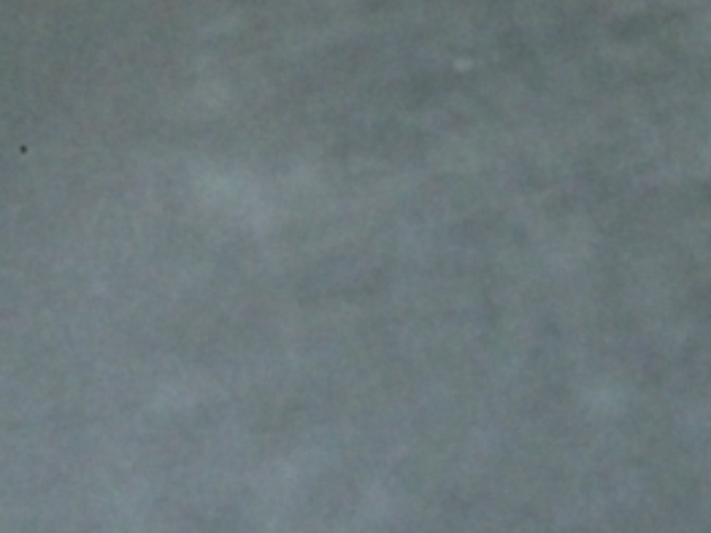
lens-to-surface at (355,74) distance: 217 mm
estimated depth of the surface at (25,77): 218 mm
the surface at (396,147) z distance from camera: 211 mm
the surface at (82,393) distance to camera: 194 mm
the surface at (660,407) distance to camera: 191 mm
the surface at (674,482) camera depth: 186 mm
the surface at (412,342) depth (from camera): 196 mm
